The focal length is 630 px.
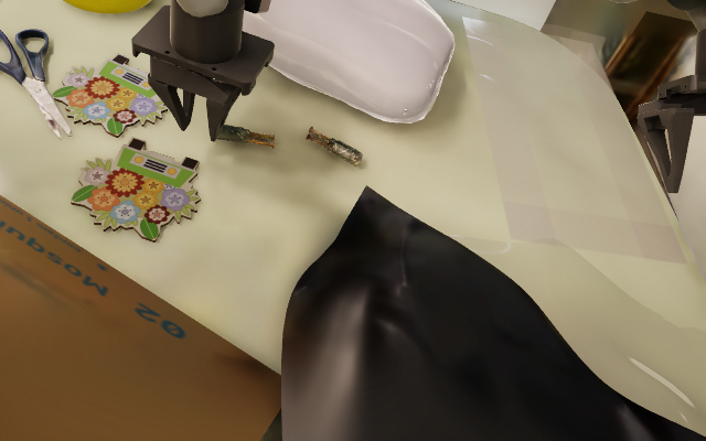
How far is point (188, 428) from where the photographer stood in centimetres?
39.0

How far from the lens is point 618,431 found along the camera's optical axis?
46.7 cm

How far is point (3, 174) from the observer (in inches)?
22.10

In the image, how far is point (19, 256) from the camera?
0.452 m

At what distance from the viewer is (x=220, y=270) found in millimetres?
549

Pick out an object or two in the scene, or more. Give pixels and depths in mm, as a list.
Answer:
- clear plastic sheet (549, 96): 828 mm
- blue handled scissors (41, 89): 629 mm
- green jeep cutout (143, 191): 580 mm

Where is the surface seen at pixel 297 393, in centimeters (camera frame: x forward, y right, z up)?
(44.9, -3.9, -12.2)

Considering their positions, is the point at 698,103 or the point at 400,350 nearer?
the point at 400,350

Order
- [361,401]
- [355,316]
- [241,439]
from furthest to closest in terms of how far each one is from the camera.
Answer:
[355,316] > [361,401] > [241,439]

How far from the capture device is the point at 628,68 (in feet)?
6.178

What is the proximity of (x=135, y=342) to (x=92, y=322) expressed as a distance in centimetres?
3.1

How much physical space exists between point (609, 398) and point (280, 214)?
0.324m

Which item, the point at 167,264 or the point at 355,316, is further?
the point at 167,264

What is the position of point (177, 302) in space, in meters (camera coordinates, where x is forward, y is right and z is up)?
(0.520, -0.144, -0.067)

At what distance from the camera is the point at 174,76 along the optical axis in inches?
20.41

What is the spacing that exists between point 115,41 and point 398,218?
39.1 centimetres

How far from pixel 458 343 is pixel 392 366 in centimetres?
5.9

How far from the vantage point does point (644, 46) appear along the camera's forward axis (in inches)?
71.89
